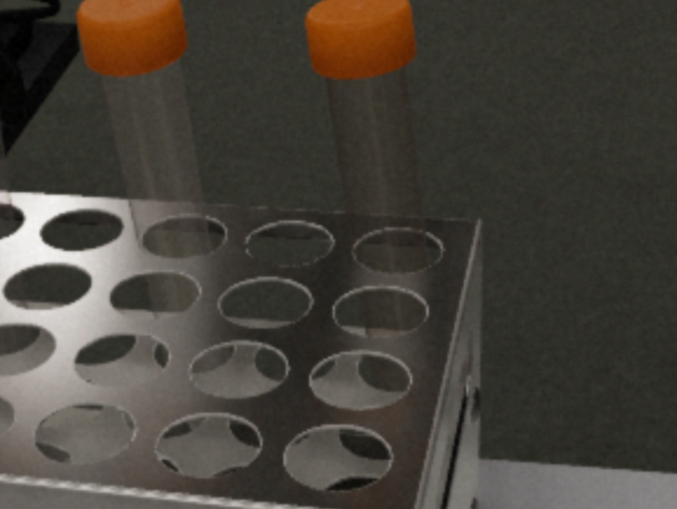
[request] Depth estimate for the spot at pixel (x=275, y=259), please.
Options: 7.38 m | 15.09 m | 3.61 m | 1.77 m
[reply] 1.77 m
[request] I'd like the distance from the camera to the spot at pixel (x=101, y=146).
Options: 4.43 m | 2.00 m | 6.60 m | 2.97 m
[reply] 2.00 m
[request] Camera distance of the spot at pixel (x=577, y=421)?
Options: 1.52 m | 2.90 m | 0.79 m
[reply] 1.52 m
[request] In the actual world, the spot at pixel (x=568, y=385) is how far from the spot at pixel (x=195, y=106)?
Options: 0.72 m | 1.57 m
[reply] 0.72 m
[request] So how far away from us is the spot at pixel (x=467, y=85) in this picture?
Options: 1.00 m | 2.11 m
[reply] 2.11 m
